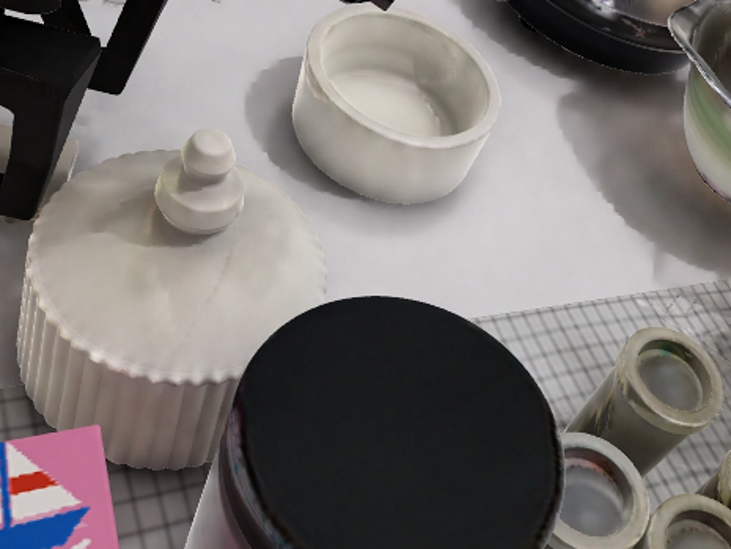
For pixel (140, 343) versus pixel (279, 66), the deeper object is pixel (279, 66).
The real-world distance between the white round container near (401, 120) and pixel (392, 383) is approximately 193 millimetres.
Relative to the camera, the white round container near (401, 120) sits at a depth of 373 millimetres.
Out of pixel (225, 55) and pixel (519, 548), the one further from the camera is pixel (225, 55).
The estimated depth of pixel (357, 442) from the camera is 189 millimetres.
Pixel (519, 548) and pixel (357, 442) sit about 38 millimetres from each other.
The depth of pixel (392, 383) is 200 millimetres.
